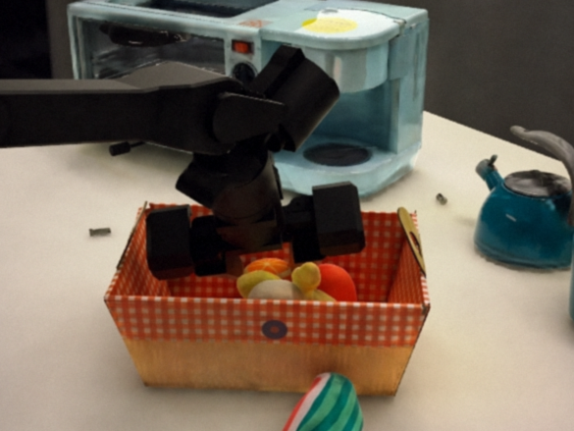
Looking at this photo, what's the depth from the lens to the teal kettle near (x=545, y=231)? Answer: ~1000 mm
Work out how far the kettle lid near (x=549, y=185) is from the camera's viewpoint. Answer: ~1017 mm
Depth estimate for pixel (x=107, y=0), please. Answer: ~1296 mm
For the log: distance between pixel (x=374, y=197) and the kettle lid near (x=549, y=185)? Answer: ~242 mm
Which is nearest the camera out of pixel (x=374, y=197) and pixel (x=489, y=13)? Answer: pixel (x=374, y=197)
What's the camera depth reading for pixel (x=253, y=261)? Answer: ~923 mm
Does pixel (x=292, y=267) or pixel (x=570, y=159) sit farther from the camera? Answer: pixel (x=570, y=159)
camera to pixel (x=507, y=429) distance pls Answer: ~767 mm
